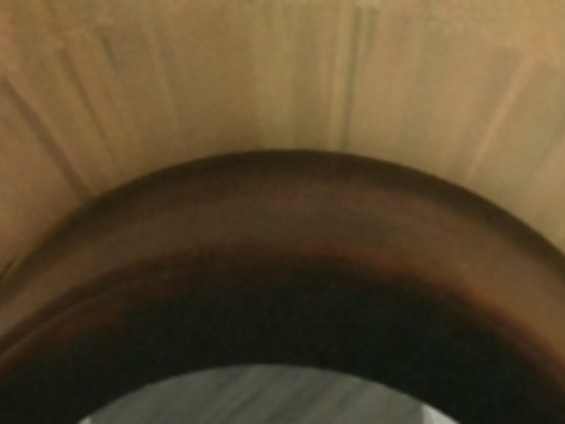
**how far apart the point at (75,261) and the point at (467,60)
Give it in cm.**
approx 2.4 centimeters

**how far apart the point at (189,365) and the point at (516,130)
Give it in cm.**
approx 2.4 centimeters

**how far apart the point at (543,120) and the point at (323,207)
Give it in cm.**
approx 1.4 centimeters

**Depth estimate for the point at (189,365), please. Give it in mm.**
Approximately 82 millimeters.

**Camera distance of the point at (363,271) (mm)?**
Approximately 82 millimeters.

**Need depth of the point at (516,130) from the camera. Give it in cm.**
Depth: 9.3 centimeters.

